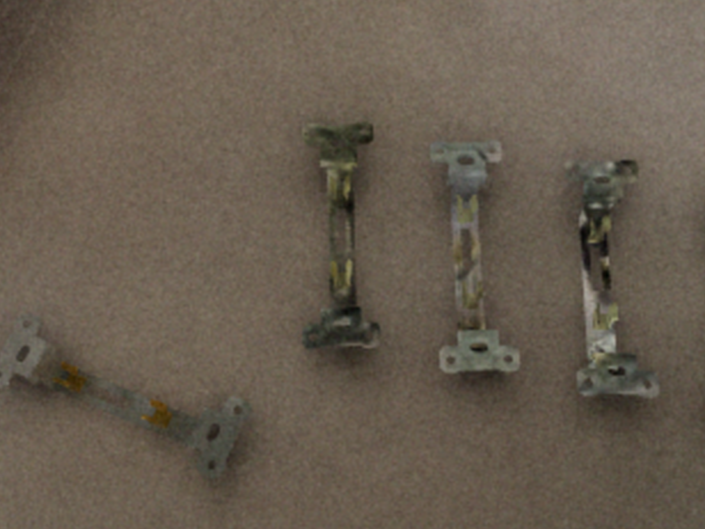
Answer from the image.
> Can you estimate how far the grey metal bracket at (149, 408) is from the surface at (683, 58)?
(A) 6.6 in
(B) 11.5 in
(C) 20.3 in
B
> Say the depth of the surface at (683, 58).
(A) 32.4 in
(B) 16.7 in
B
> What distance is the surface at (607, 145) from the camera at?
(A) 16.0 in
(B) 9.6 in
A
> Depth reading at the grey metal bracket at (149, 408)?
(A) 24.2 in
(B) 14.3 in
B
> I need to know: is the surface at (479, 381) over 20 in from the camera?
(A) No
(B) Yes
A
